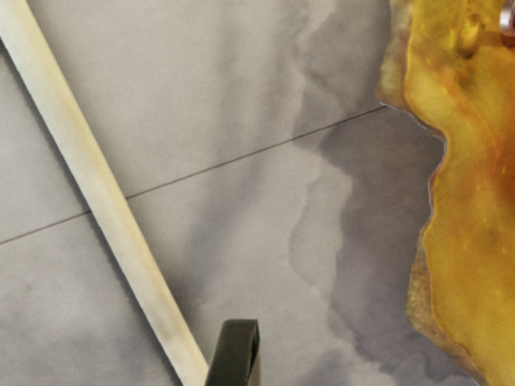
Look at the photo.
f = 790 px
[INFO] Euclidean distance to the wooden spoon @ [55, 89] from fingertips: 14.7 cm
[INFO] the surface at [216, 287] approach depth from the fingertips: 10.8 cm
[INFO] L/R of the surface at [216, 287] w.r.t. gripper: left
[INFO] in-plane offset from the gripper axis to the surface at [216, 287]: left by 6.6 cm and down by 3.4 cm
